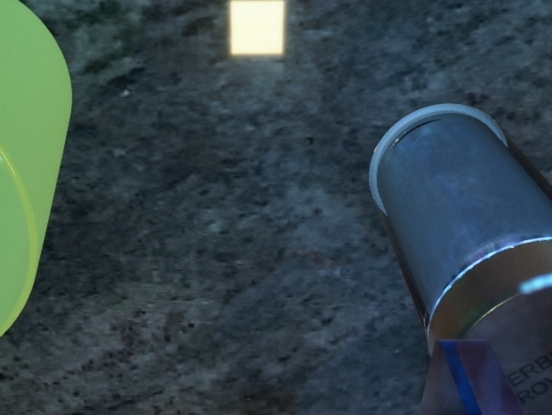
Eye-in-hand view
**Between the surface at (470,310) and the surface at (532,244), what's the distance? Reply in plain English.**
Straight-line distance, the surface at (470,310) to the surface at (532,244): 1.8 cm.

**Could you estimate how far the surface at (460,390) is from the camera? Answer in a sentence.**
The surface at (460,390) is at a depth of 8.3 cm.

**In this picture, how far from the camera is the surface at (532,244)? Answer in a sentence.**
The surface at (532,244) appears at a camera distance of 13.3 cm.

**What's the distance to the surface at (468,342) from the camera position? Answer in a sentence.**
Along the camera's viewing axis, the surface at (468,342) is 9.1 cm out.

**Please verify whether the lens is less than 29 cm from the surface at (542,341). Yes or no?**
Yes.

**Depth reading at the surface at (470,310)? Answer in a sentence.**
Measured from the camera, the surface at (470,310) is 12.9 cm away.

